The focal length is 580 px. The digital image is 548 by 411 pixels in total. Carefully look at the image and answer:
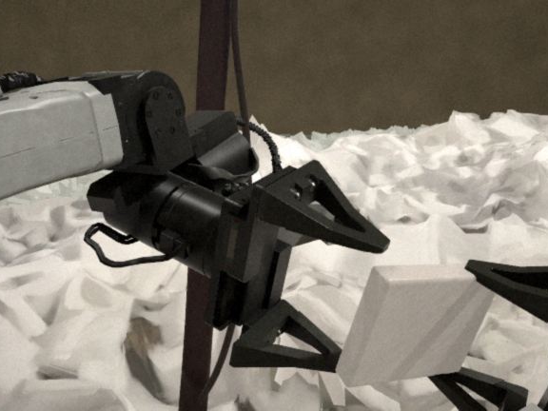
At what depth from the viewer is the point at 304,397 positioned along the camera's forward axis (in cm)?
86.8

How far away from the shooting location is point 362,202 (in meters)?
1.781

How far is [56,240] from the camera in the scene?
164.2cm

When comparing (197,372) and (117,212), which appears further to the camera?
(197,372)

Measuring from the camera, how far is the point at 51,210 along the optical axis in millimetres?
1654

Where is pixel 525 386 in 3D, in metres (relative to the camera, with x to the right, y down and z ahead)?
(0.356, 0.257, 0.823)

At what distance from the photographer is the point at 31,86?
38.0 cm

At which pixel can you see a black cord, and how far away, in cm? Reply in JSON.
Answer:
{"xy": [235, 36], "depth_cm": 56.0}

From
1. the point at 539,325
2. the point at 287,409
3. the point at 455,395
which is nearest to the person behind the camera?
the point at 455,395

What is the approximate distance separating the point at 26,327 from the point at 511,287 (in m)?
0.673

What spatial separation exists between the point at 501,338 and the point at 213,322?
0.675 metres

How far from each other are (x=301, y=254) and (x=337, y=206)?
637 millimetres

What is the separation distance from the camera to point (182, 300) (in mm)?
927

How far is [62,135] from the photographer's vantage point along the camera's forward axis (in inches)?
13.41

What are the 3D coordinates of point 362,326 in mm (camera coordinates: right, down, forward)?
(54, 75, 359)

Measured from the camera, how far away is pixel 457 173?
2240 mm

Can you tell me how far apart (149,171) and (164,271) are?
0.665 metres
